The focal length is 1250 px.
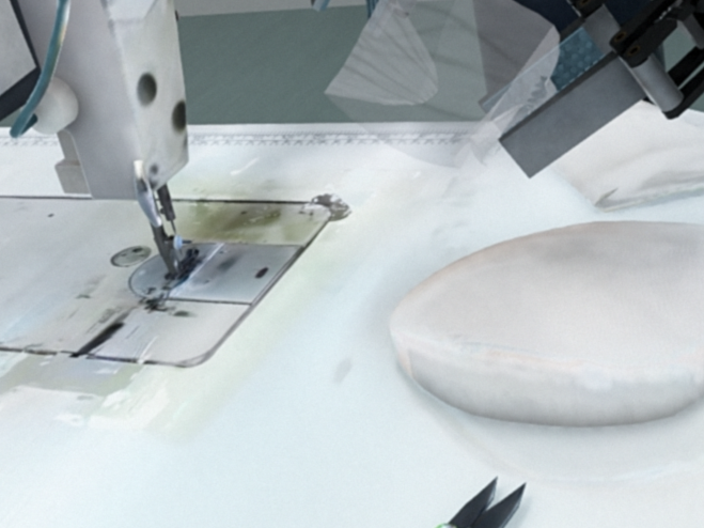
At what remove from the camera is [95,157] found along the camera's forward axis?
0.682m

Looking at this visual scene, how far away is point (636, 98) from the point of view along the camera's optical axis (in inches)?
21.65

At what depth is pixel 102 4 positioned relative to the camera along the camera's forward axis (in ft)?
2.078

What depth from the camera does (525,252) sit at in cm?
62.0

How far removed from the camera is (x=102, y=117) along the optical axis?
0.665 meters

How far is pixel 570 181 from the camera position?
28.87 inches

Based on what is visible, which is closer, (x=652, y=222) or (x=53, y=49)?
(x=53, y=49)

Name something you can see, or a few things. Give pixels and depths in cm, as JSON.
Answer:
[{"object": "sewing machine plate", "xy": [225, 263], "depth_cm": 74.7}, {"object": "green handled thread snips", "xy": [472, 516], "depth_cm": 49.8}]

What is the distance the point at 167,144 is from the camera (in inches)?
27.27

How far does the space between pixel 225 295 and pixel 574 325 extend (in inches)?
9.09

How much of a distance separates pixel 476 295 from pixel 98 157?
0.231 metres

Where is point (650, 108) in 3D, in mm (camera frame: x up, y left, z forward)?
(96, -184, 773)

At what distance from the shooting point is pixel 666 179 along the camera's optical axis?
2.312ft

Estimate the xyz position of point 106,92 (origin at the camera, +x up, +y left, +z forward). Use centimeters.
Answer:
(9.0, 12.8, 65.5)

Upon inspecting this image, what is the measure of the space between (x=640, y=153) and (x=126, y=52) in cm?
29.8

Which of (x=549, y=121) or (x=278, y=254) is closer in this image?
(x=549, y=121)

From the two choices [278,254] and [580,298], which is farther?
[278,254]

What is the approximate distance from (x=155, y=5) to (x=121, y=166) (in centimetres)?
8.8
